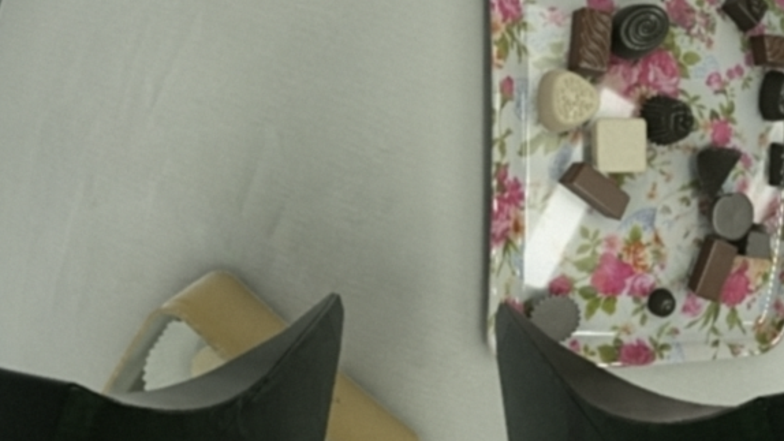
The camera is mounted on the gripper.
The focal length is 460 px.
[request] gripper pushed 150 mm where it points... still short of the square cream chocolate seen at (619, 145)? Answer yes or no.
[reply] no
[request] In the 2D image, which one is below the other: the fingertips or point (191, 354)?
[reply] point (191, 354)
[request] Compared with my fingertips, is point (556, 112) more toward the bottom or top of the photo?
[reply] top
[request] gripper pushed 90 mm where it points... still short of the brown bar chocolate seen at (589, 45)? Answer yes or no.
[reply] yes
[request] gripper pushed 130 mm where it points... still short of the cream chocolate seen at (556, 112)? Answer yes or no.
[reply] no
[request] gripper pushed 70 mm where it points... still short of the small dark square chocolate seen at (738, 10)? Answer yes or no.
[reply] yes
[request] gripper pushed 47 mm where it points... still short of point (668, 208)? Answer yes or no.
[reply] yes
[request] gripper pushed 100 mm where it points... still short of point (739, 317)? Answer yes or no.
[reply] no
